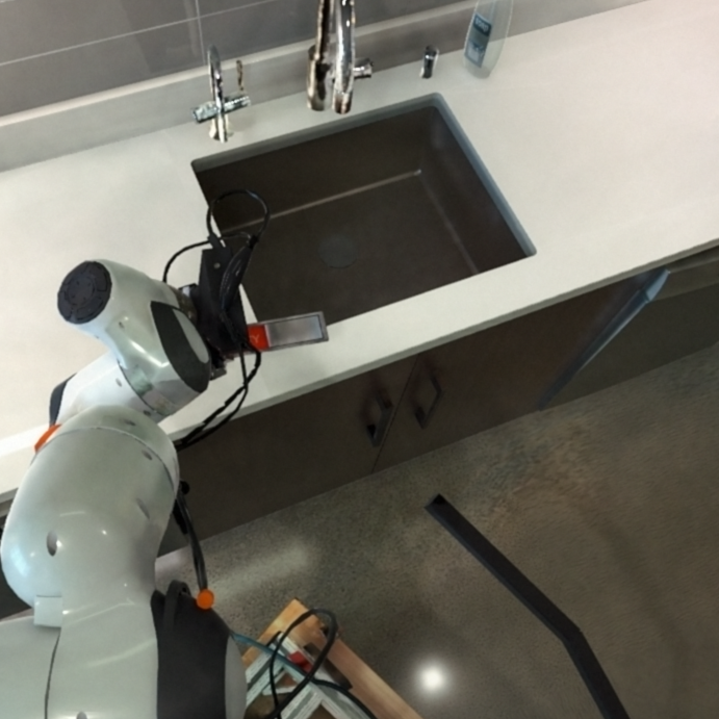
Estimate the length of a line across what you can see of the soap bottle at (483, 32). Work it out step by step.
Physical span ~ 7.2 cm
Opposite edges: (469, 29), (505, 38)
Span in pixels = sqrt((505 - 469)**2 + (38 - 29)**2) = 37 px
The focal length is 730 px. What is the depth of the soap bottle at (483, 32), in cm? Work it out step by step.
Distance from the camera = focal length * physical span / span in pixels = 730 * 7.2 / 37 = 142.1 cm
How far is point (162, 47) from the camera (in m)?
1.235
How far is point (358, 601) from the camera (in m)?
1.885
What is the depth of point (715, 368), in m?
2.224
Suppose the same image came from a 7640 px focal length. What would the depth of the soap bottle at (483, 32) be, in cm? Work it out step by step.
Distance from the camera = focal length * physical span / span in pixels = 7640 * 7.2 / 37 = 1486.7 cm
